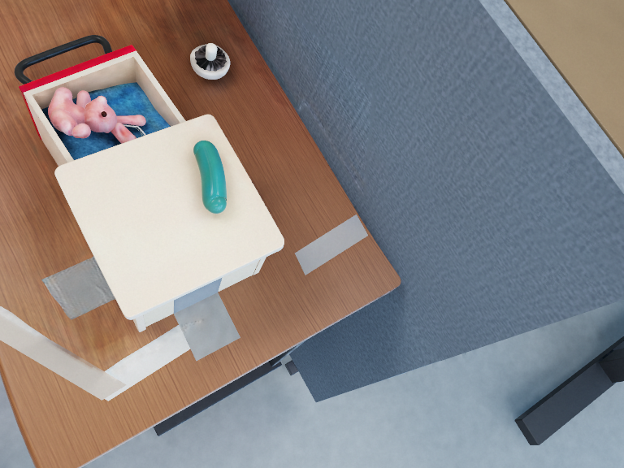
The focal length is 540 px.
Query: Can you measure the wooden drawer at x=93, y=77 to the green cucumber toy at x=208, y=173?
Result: About 170 millimetres.
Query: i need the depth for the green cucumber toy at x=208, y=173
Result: Estimated at 473 millimetres.
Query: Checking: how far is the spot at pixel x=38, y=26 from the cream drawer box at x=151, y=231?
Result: Approximately 337 millimetres.
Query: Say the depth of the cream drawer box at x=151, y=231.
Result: Close to 465 millimetres.
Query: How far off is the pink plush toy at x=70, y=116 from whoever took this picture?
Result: Estimated at 499 millimetres.
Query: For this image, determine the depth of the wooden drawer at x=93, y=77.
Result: Around 532 millimetres.
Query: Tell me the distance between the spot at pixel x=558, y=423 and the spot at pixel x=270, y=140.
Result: Close to 1123 millimetres.
